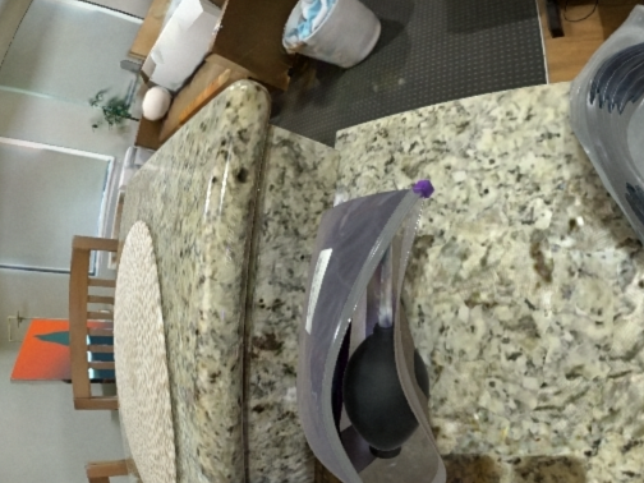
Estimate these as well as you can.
The round woven placemat seen at (147, 415) is at a depth of 33.7 cm.
The point at (509, 268) is at a depth of 18.7 cm.
The point at (559, 97) is at a depth of 17.1 cm.
The point at (321, 109) is at a depth of 182.2 cm.
The white bin seen at (337, 28) is at a depth of 141.6 cm.
The wooden chair seen at (77, 300) is at a depth of 80.3 cm.
